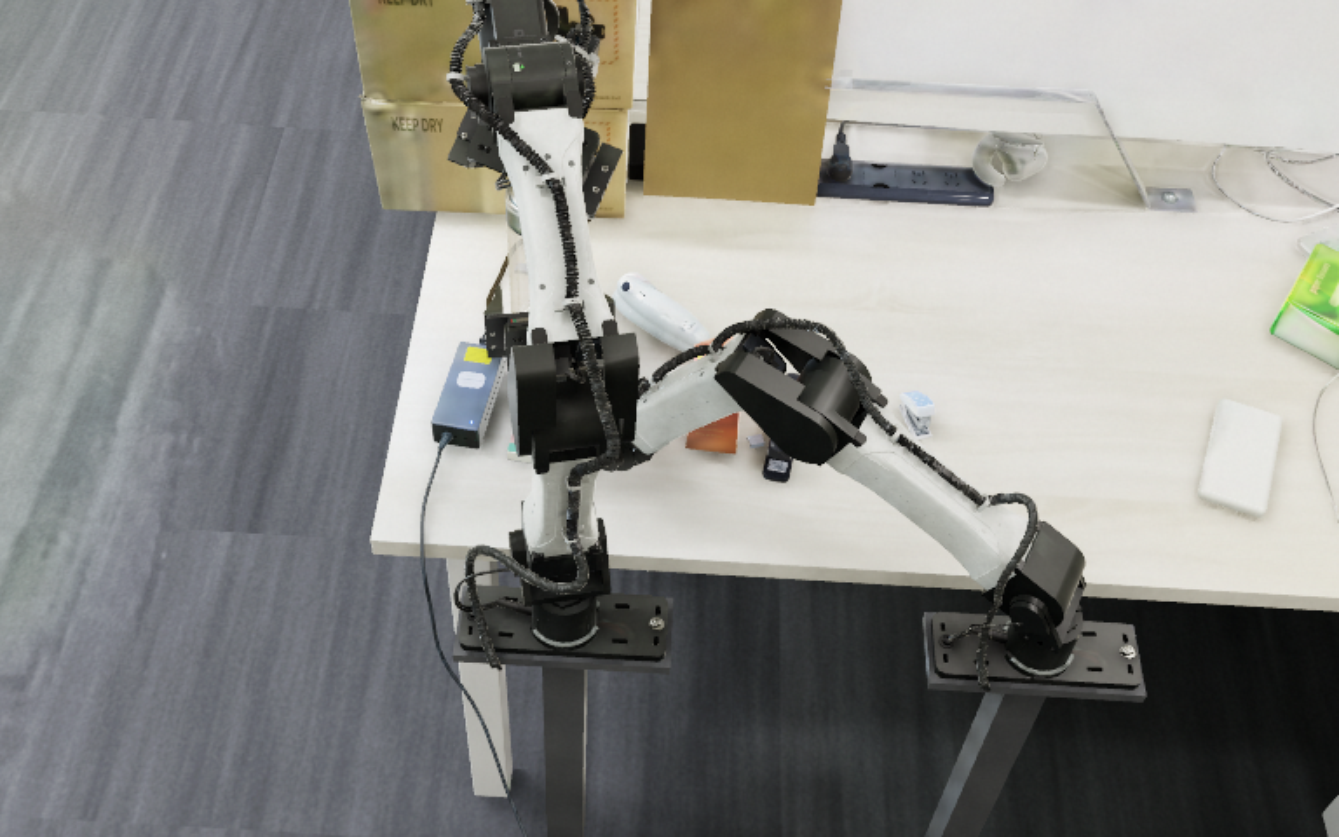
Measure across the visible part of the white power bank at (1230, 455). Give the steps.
Actual size ≈ 7.3 cm
Edge pixels: (1206, 450), (1274, 465)
Size in the image = sqrt((1274 - 1206)^2 + (465 - 450)^2) = 70 px
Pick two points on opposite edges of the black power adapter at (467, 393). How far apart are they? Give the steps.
Actual size ≈ 6.0 cm
Edge pixels: (442, 385), (495, 402)
Size in the image = sqrt((495 - 442)^2 + (402 - 385)^2) = 56 px
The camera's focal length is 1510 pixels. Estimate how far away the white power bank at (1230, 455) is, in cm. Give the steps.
Depth = focal length * actual size / size in the image = 1510 * 7.3 / 70 = 157.5 cm
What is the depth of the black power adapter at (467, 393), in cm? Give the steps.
Depth = focal length * actual size / size in the image = 1510 * 6.0 / 56 = 161.8 cm
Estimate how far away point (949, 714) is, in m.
2.27
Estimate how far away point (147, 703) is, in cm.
222.0
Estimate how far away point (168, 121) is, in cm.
305.5
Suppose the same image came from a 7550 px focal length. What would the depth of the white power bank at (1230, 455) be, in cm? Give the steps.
Depth = focal length * actual size / size in the image = 7550 * 7.3 / 70 = 787.4 cm
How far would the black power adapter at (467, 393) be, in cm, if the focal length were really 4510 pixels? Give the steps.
Depth = focal length * actual size / size in the image = 4510 * 6.0 / 56 = 483.2 cm
